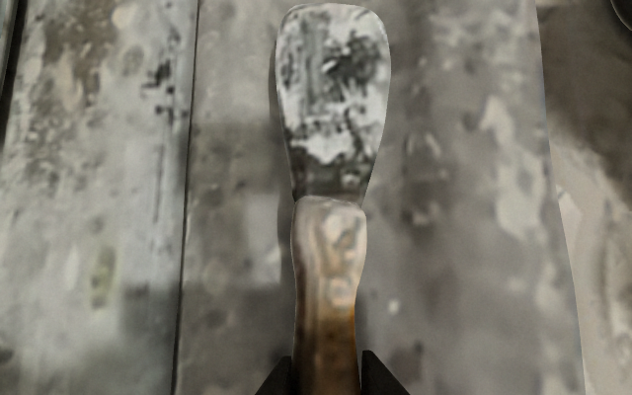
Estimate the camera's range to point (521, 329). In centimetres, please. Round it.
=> Around 12cm.
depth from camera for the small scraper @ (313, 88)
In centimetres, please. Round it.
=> Around 12cm.
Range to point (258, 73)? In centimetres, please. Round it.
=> Around 15cm.
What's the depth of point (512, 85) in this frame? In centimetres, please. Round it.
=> Around 14cm.
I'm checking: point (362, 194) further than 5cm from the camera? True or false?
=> True.
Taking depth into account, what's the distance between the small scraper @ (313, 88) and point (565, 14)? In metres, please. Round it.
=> Around 0.16m.
